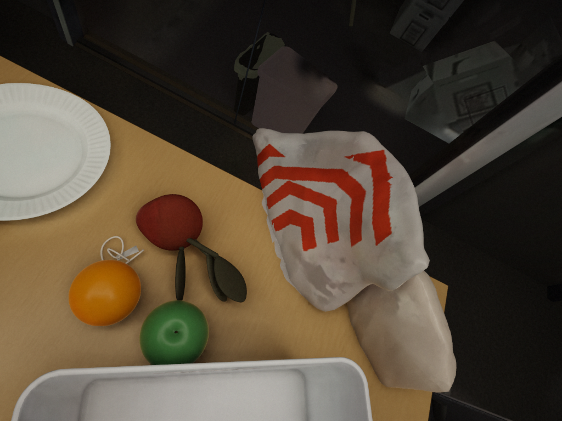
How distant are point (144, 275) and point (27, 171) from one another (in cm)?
22.1

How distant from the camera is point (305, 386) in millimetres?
444

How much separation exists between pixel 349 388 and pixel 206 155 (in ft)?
4.928

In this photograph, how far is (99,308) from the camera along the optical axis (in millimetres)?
373

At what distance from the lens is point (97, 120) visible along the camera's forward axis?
504mm

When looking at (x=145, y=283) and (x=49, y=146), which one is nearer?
(x=145, y=283)

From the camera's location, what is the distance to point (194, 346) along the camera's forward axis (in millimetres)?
371

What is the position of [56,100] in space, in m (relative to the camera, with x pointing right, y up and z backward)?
(-0.342, 0.167, -0.505)

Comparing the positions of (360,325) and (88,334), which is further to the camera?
(360,325)

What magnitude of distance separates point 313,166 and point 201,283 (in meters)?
0.232

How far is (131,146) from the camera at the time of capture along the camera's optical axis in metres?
0.523

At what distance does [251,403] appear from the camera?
1.387 feet

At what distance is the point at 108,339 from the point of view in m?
0.412

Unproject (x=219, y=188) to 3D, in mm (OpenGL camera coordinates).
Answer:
(-99, 36, -536)

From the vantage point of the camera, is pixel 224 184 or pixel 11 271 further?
pixel 224 184

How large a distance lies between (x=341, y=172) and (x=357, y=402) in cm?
27.6

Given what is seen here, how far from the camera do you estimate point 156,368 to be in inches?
10.85
